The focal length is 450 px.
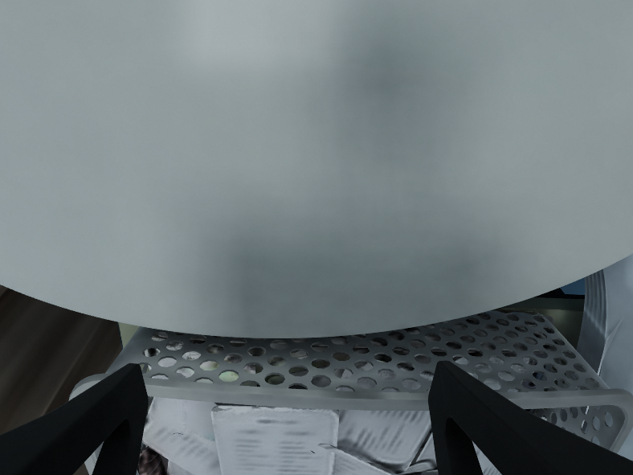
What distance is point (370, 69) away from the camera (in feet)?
0.497

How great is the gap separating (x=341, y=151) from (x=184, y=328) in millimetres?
108

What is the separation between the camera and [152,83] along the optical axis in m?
0.153

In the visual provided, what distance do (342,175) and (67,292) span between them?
141 millimetres

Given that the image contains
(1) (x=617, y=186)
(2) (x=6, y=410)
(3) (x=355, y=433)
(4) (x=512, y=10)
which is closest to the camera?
(4) (x=512, y=10)

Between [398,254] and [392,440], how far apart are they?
0.115 m

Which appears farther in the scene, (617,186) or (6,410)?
(6,410)

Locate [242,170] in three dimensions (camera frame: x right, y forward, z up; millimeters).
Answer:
(-28, 168, 25)

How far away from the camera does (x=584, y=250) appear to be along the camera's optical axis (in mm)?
182

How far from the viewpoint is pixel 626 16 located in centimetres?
13.7

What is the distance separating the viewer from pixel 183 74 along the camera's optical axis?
15.2 cm

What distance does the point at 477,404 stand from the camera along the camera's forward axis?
8.1cm

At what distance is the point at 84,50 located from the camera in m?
0.146

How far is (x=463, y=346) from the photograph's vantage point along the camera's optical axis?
22.2 cm

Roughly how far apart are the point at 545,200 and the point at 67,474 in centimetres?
18.6

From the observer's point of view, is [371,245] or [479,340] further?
[479,340]

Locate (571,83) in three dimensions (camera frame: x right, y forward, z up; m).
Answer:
(0.101, 0.151, 0.060)
